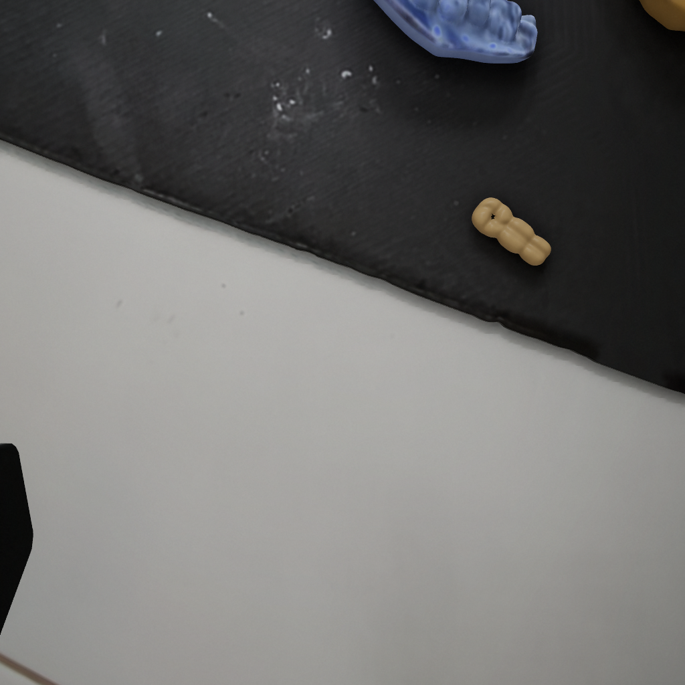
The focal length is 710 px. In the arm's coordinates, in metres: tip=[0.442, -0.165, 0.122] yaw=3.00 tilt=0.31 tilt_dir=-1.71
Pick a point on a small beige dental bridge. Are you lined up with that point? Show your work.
Small beige dental bridge: pixel (514, 237)
Where the gripper would land: (363, 375)
Offset right in the image ≈ 0.043 m
Offset up in the image ≈ 0.040 m
Image right, in the arm's axes = (cos(yaw), sin(yaw)) = (cos(3.00), sin(3.00)) = (-0.990, 0.141)
Image up, in the arm's axes = (-sin(yaw), cos(yaw)) = (-0.141, -0.990)
Move = offset right · image right + offset up · image up = 0.043 · (-0.990, 0.141) + 0.040 · (-0.141, -0.990) = (-0.048, -0.034) m
Goal = tip + move = (0.442, -0.165) + (-0.048, -0.034) = (0.394, -0.199) m
Length of the move = √((-0.048)² + (-0.034)²) = 0.059 m
Lined up (within 0.02 m)? 0.059 ≥ 0.02, so no
